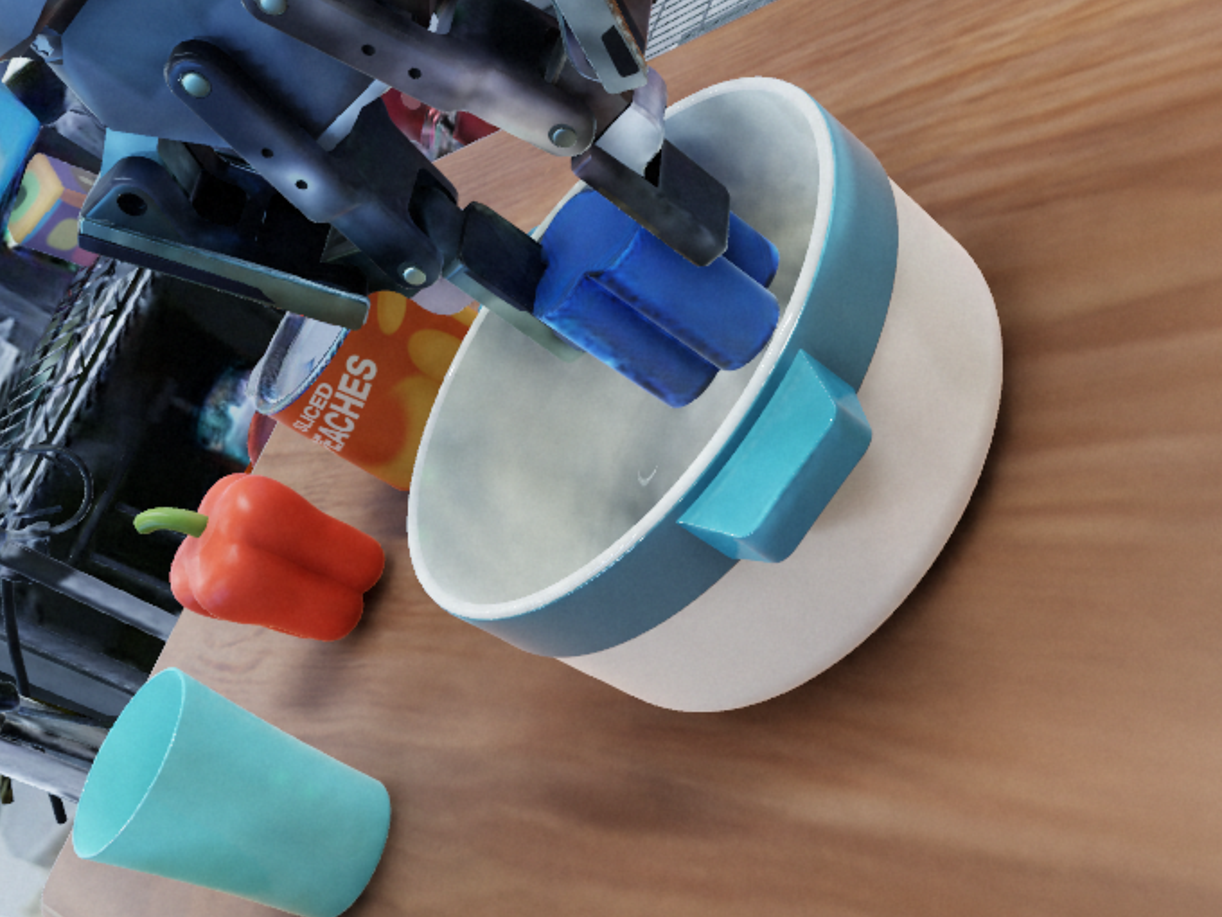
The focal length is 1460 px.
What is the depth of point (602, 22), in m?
0.256
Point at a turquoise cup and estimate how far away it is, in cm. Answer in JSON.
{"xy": [185, 801], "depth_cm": 34.4}
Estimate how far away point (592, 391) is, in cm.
36.0
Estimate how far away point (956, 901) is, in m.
0.235
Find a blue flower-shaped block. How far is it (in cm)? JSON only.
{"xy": [680, 310], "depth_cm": 30.5}
